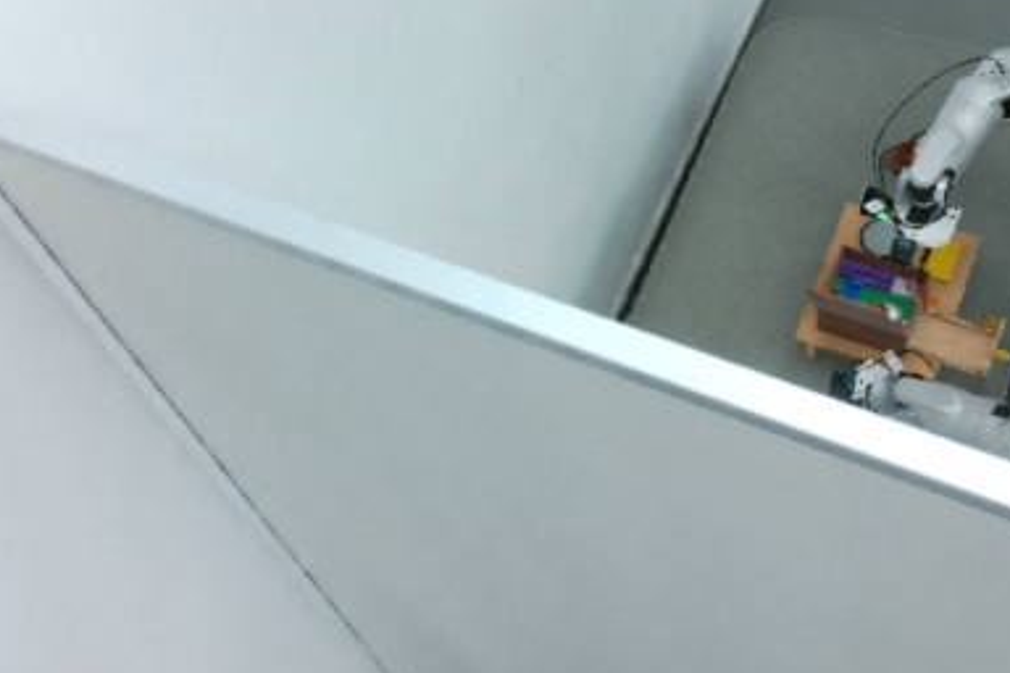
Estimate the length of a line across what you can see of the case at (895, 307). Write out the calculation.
Real span ≈ 25.7 cm
Edges: (823, 283), (996, 341)
Apparent span = √((996 − 823)² + (341 − 283)²) = 182 px
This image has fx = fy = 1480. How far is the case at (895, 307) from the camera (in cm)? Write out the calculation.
Distance from the camera = focal length × real span ÷ apparent span = 1480 × 25.7 ÷ 182 = 209.0 cm
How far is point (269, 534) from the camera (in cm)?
160.3
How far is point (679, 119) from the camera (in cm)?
279.0
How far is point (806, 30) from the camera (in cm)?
262.5
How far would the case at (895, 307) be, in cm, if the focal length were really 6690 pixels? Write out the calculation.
Distance from the camera = focal length × real span ÷ apparent span = 6690 × 25.7 ÷ 182 = 944.7 cm
